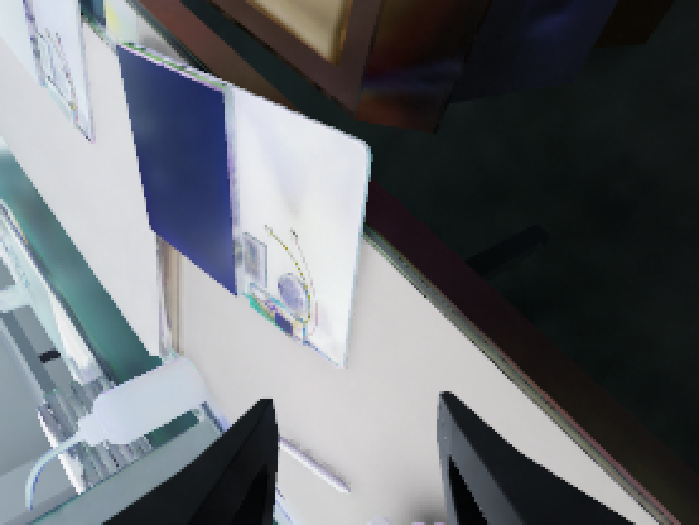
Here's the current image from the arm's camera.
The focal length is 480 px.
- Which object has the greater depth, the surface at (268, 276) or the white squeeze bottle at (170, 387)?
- the white squeeze bottle at (170, 387)
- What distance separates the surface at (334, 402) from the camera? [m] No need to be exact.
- about 0.34 m
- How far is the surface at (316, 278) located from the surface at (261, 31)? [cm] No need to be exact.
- about 24 cm
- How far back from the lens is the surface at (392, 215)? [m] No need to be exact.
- about 0.27 m
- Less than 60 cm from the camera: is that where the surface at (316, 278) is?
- yes
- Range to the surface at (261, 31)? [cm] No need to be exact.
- about 42 cm
